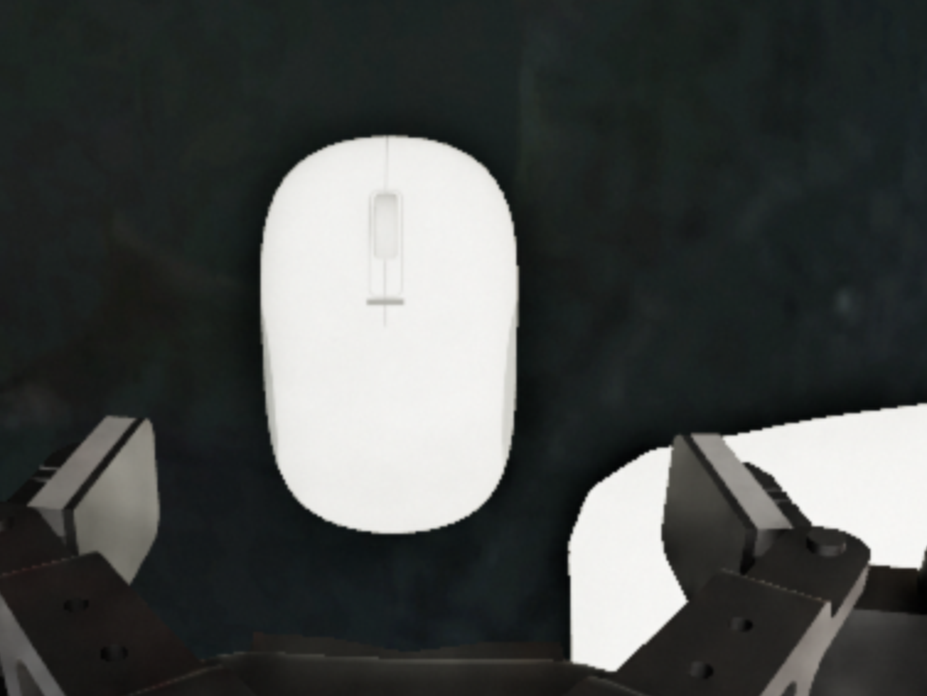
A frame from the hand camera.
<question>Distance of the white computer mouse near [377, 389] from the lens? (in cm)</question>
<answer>19.9 centimeters</answer>
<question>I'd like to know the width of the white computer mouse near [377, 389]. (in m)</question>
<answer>0.057 meters</answer>
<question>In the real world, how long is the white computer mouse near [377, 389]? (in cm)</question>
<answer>9.6 centimeters</answer>
